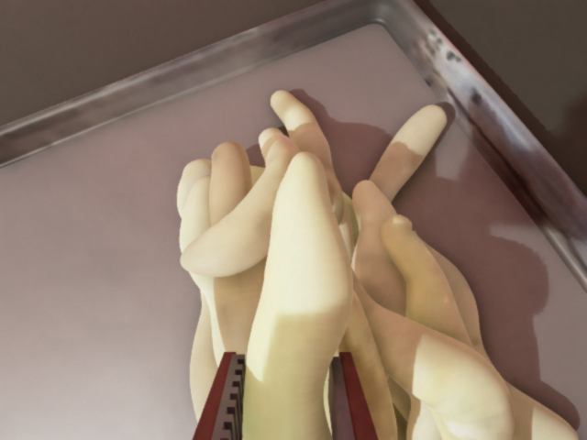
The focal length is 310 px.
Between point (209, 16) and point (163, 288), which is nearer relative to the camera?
point (163, 288)

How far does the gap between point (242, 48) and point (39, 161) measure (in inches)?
8.34

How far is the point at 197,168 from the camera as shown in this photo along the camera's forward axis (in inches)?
8.37

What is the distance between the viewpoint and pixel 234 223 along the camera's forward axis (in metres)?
0.148

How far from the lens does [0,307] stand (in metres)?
0.238

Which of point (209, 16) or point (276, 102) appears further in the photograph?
point (209, 16)

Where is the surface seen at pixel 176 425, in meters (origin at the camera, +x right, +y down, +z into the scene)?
(-0.075, 0.132, 0.199)

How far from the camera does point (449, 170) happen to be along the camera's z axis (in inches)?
9.45

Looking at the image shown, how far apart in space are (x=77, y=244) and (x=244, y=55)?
0.218m

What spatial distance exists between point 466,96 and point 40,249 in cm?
36.4

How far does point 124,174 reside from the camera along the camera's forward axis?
0.268 meters

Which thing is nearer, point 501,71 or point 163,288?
point 163,288

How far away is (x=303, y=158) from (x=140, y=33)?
1.118ft

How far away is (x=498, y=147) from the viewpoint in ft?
0.765

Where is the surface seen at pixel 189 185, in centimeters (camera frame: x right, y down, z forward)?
(-6.8, -2.3, 20.4)

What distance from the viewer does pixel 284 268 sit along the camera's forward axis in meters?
0.084

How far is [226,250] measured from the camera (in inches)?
5.64
